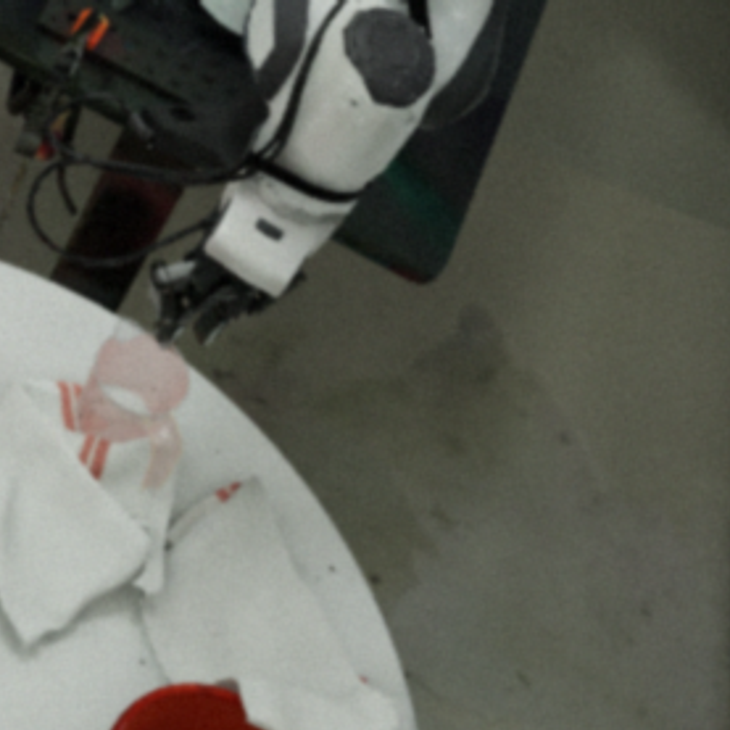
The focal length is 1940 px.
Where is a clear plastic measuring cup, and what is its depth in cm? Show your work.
Position in the image: (133, 354)
Edge pixels: (90, 376), (181, 434)
Size in pixels = sqrt((181 - 90)**2 + (434 - 376)**2) = 108 px
True size ~ 8.9 cm
Distance = focal length * true size / size in pixels = 1940 * 8.9 / 108 = 159.9 cm
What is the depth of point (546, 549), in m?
2.701
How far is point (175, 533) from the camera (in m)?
1.604
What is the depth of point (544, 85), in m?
3.221
